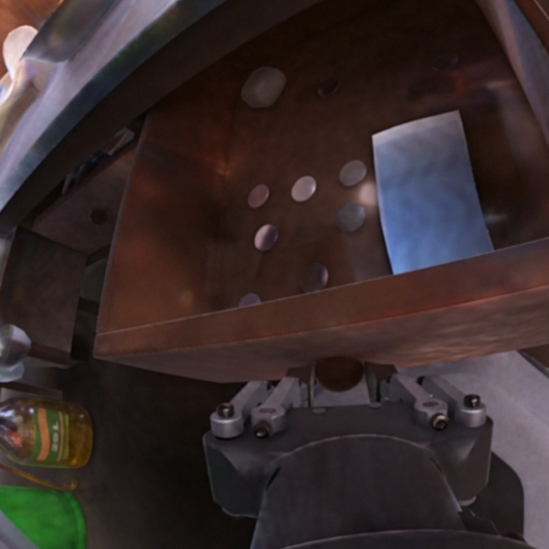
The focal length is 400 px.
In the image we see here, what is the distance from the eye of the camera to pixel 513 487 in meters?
0.34

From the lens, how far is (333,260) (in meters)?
0.30

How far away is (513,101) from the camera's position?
241 mm

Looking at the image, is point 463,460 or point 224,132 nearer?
point 463,460

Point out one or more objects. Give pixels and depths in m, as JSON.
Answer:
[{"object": "plastic oil bottle", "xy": [21, 430], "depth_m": 1.154}, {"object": "pale blue rectangular sheet", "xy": [428, 159], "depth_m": 0.262}]

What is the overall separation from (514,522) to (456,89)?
1.473ft

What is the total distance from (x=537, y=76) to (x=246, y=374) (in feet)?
0.95

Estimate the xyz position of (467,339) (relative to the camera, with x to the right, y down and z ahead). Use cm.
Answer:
(9.7, 3.4, 18.2)

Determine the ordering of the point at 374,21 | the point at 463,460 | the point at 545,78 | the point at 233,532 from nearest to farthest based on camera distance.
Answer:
the point at 463,460, the point at 545,78, the point at 374,21, the point at 233,532

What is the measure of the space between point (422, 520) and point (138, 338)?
0.22 metres

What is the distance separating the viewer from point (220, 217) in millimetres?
406

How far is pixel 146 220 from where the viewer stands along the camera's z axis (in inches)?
12.88

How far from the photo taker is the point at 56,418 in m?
1.29

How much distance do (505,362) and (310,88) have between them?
0.40 meters

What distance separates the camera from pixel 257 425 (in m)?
0.11

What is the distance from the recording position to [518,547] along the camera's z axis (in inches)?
1.37

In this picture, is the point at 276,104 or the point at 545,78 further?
the point at 276,104

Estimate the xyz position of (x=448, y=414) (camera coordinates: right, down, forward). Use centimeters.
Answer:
(5.7, 4.7, 11.7)
